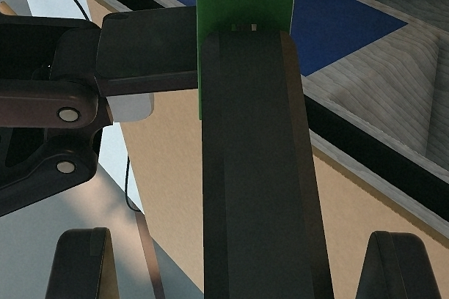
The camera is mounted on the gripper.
**How far across, left or right, is the surface at column 268, row 8 from the jaws?**
right: 0.006 m

**Looking at the image, is the surface at column 130, row 142 situated on the gripper's left or right?**
left

**Would the gripper still be short of the surface at column 13, row 27 after advancing 0.04 m in the direction it points? (Y/N)**
Y

**I'd like the distance from the camera to the surface at column 130, row 142.**
0.500 m

